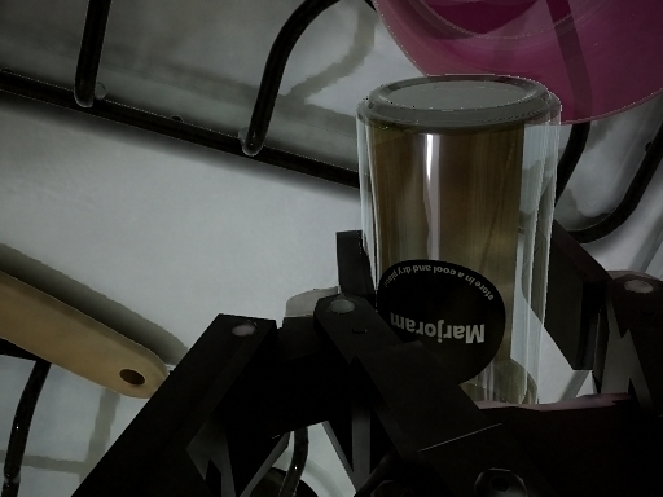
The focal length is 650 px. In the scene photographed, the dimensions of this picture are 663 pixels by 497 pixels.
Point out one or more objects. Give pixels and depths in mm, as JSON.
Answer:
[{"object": "wooden spatula", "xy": [93, 344], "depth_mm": 268}, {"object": "burner grate", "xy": [88, 96], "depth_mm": 215}]

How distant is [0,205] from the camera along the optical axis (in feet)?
0.82

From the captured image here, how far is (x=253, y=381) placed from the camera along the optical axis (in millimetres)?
115

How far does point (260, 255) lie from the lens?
0.28 m

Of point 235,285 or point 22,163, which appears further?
point 235,285

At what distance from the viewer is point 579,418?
0.10 metres

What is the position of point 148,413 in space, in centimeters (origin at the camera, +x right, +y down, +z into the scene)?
(-2.7, 2.5, 9.7)

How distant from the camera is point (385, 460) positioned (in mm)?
92

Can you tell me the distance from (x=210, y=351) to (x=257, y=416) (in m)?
0.02

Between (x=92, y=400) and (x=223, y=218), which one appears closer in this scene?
(x=223, y=218)

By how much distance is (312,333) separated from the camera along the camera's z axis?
12.6 cm

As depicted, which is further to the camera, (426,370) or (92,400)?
(92,400)

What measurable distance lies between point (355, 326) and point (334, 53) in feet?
0.59

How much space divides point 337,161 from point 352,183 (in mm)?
14

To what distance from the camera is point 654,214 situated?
0.29 meters

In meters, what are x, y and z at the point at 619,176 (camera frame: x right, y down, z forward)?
(0.130, -0.032, 0.293)

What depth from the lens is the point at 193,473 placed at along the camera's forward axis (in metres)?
0.09

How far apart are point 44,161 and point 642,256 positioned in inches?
10.24
